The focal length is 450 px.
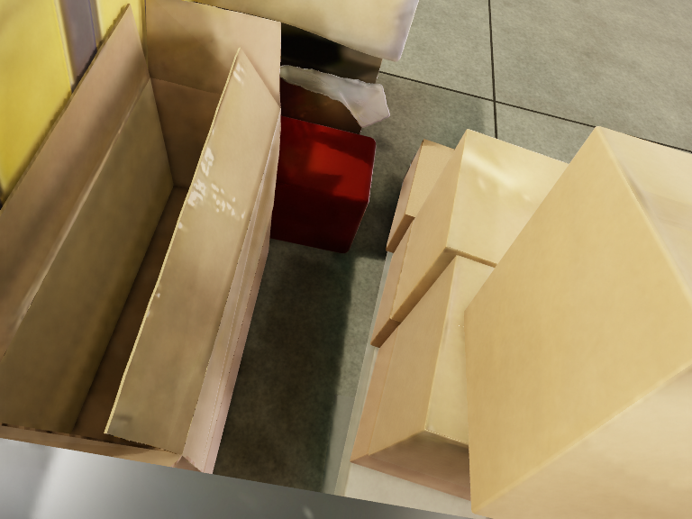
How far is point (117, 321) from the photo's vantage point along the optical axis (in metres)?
1.01

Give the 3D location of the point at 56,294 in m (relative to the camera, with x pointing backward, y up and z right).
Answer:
(-0.723, -0.056, -0.464)

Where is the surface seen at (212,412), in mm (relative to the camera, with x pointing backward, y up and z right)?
(-844, -286, -250)

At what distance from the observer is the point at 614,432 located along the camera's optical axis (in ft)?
1.12

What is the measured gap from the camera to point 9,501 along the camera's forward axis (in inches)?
16.95

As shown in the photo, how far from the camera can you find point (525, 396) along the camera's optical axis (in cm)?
45.5

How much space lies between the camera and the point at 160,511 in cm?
45.0

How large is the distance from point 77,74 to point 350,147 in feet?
2.49

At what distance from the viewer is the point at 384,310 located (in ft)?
3.76

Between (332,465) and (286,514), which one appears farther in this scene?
(332,465)

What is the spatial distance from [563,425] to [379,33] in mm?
912

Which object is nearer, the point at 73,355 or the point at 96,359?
the point at 73,355

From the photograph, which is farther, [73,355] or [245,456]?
[245,456]

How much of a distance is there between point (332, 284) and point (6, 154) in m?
0.98

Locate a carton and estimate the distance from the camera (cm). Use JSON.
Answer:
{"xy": [386, 304], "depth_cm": 113.6}

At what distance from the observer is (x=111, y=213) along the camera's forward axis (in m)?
0.86

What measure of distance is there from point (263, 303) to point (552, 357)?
40.74 inches

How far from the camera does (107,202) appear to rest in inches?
32.94
